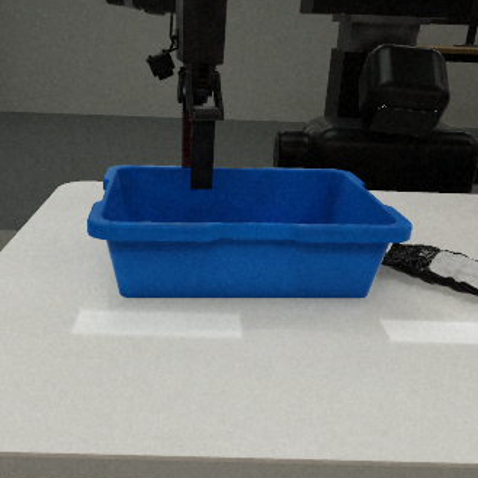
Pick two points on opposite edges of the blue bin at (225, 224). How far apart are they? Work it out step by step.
Actual size ≈ 30.3 cm
Edge pixels: (87, 231), (410, 231)
Size in the image = 410 − 87 = 323 px
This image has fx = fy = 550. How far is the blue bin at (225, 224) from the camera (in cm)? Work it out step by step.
Depth = focal length × actual size ÷ size in the image = 550 × 30.3 ÷ 323 = 51.6 cm
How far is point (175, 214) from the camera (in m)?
0.72
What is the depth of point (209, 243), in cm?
52.9
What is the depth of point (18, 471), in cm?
36.4
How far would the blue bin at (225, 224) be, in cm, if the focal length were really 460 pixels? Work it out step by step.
Depth = focal length × actual size ÷ size in the image = 460 × 30.3 ÷ 323 = 43.2 cm
